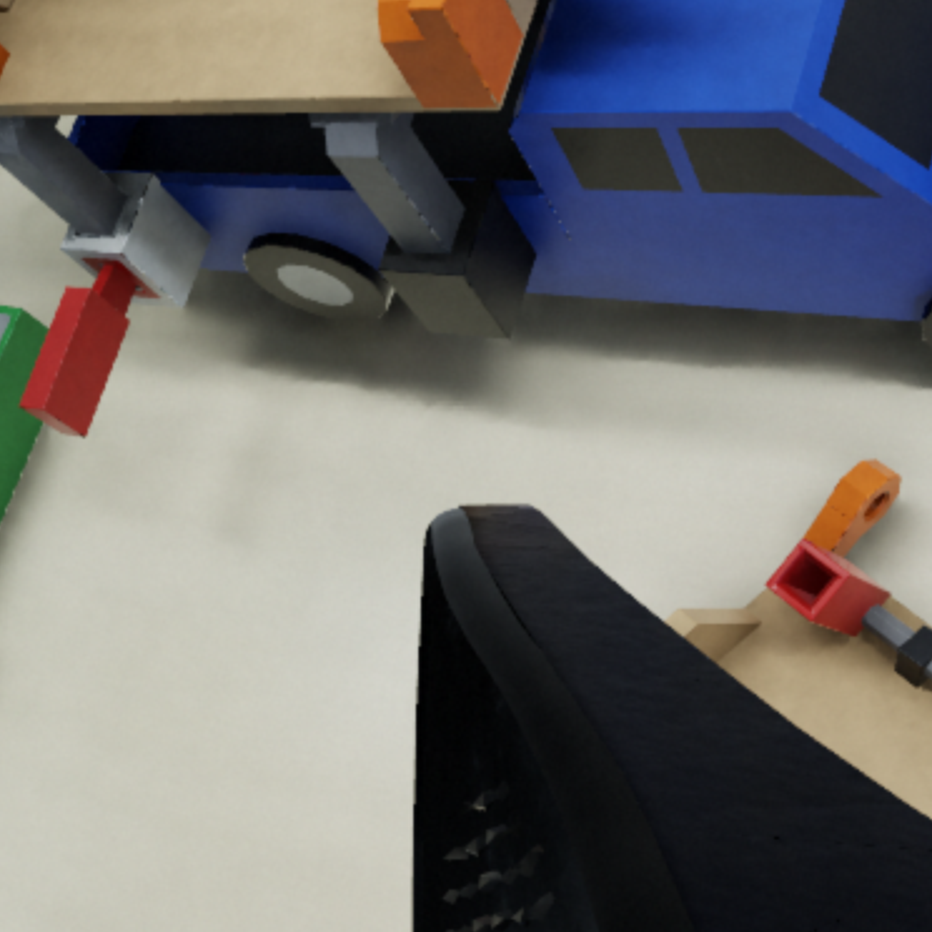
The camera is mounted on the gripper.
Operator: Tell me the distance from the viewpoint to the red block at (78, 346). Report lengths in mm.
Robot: 338 mm.
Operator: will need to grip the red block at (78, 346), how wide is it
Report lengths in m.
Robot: Around 0.020 m across.
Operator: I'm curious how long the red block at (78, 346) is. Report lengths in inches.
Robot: I'd put the red block at (78, 346) at 1.8 in.
